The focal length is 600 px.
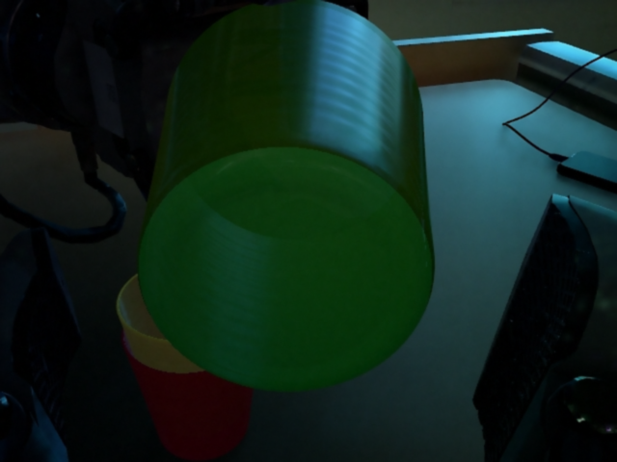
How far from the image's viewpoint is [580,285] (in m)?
0.08

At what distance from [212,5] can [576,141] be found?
73.1cm

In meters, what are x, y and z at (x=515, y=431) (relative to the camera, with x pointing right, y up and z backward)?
(0.033, -0.032, -0.097)

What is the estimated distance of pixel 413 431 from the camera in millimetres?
378

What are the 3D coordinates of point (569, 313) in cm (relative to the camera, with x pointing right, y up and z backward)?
(3.5, -1.1, -8.1)

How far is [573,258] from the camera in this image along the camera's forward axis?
87 mm

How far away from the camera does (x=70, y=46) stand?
0.729 ft

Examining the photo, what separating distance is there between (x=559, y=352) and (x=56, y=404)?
83 mm

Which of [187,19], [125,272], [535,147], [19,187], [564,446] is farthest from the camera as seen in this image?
[535,147]

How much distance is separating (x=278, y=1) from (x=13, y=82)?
151 millimetres

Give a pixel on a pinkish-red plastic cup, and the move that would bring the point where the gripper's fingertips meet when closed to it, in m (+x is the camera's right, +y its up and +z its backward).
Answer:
[213,425], offset (-0.049, -0.110, -0.206)

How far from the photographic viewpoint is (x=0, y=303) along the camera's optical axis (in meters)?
0.10

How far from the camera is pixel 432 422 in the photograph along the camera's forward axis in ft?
1.26

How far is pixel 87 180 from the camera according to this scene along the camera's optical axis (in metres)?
0.30

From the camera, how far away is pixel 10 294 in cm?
10.1

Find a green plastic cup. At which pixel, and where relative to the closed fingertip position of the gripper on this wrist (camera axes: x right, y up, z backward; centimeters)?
(276, 133), offset (-0.2, 1.5, 2.8)

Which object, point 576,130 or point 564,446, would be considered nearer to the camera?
point 564,446

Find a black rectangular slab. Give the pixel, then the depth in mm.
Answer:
(594, 171), 682 mm

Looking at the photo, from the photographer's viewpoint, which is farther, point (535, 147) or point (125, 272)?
point (535, 147)

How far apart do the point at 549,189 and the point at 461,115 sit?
0.23 meters
